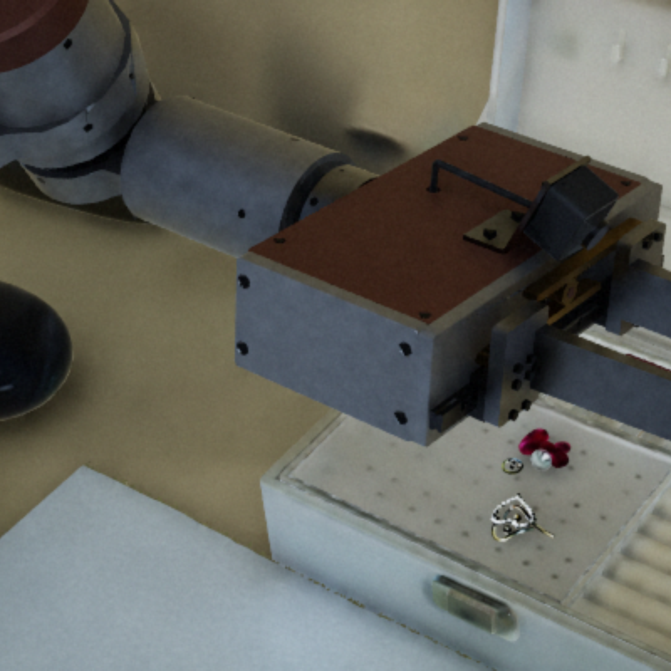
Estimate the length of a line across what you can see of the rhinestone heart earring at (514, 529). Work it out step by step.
True size ≈ 1.9 cm
Edges: (501, 541), (535, 513)
Size in the image = sqrt((535 - 501)^2 + (541 - 513)^2) = 44 px
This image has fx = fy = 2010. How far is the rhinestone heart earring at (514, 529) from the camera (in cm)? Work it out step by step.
Distance from the camera = focal length * true size / size in the image = 2010 * 1.9 / 44 = 86.8 cm
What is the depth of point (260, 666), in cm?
87.4
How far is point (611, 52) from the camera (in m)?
0.928
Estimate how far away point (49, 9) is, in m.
0.729
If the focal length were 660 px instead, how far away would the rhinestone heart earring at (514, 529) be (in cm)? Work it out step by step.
Distance from the camera = focal length * true size / size in the image = 660 * 1.9 / 44 = 28.5 cm
